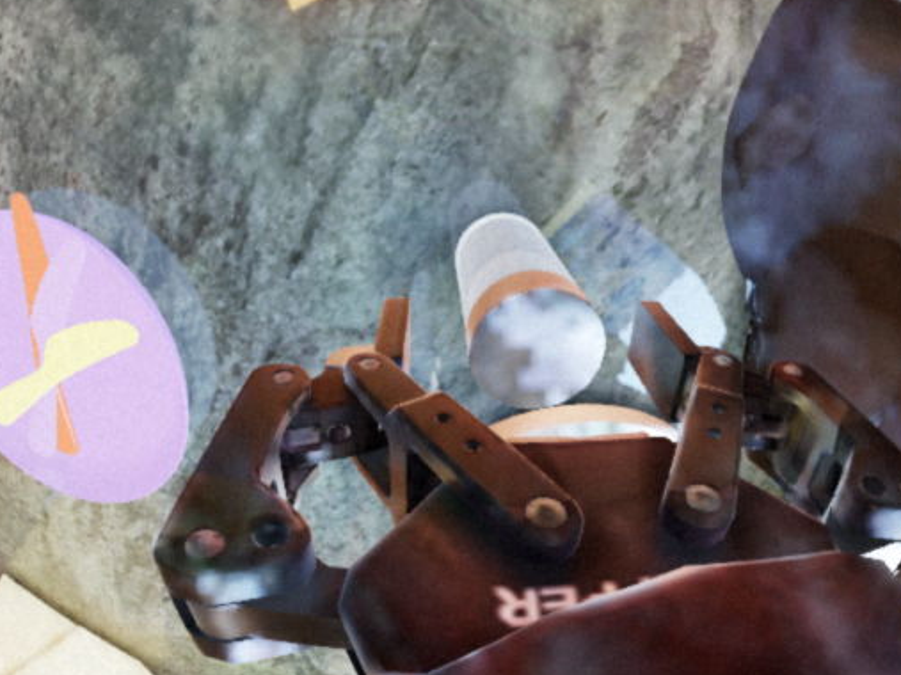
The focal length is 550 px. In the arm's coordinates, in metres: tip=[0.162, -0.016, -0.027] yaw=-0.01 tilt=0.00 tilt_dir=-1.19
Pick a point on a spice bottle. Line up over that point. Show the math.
Spice bottle: at (493, 253)
Where the gripper would land: (506, 287)
Offset right in the image: about -0.005 m
Offset up in the image: about 0.013 m
Image right, in the arm's axes = (cos(yaw), sin(yaw)) = (cos(-0.01), sin(-0.01)) = (1.000, -0.010)
Image up, in the arm's axes = (-sin(yaw), cos(yaw)) = (0.010, 1.000)
Move = offset right * image right + offset up * image up = -0.005 * (1.000, -0.010) + 0.013 * (0.010, 1.000) = (-0.005, 0.013) m
New position = tip + move = (0.162, -0.016) + (-0.005, 0.013) = (0.157, -0.003) m
Distance to move = sqrt((-0.005)^2 + 0.013^2) = 0.014 m
Already lined up (within 0.02 m)? 0.014 < 0.02, so yes
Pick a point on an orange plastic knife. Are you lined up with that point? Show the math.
Orange plastic knife: at (18, 203)
Where the gripper would land: (506, 287)
Offset right in the image: about -0.225 m
Offset up in the image: about 0.027 m
Image right, in the arm's axes = (cos(yaw), sin(yaw)) = (cos(-0.01), sin(-0.01)) = (1.000, -0.010)
Image up, in the arm's axes = (-sin(yaw), cos(yaw)) = (0.010, 1.000)
Move = offset right * image right + offset up * image up = -0.225 * (1.000, -0.010) + 0.027 * (0.010, 1.000) = (-0.225, 0.029) m
New position = tip + move = (0.162, -0.016) + (-0.225, 0.029) = (-0.063, 0.013) m
Distance to move = sqrt((-0.225)^2 + 0.029^2) = 0.227 m
Lined up (within 0.02 m)? 0.227 >= 0.02, so no
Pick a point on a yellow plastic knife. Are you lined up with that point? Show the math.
Yellow plastic knife: at (119, 334)
Where the gripper would land: (506, 287)
Offset right in the image: about -0.166 m
Offset up in the image: about -0.031 m
Image right, in the arm's axes = (cos(yaw), sin(yaw)) = (cos(-0.01), sin(-0.01)) = (1.000, -0.010)
Image up, in the arm's axes = (-sin(yaw), cos(yaw)) = (0.010, 1.000)
Move = offset right * image right + offset up * image up = -0.166 * (1.000, -0.010) + (-0.031) * (0.010, 1.000) = (-0.166, -0.029) m
New position = tip + move = (0.162, -0.016) + (-0.166, -0.029) = (-0.004, -0.045) m
Distance to move = sqrt((-0.166)^2 + (-0.029)^2) = 0.169 m
Lined up (within 0.02 m)? 0.169 >= 0.02, so no
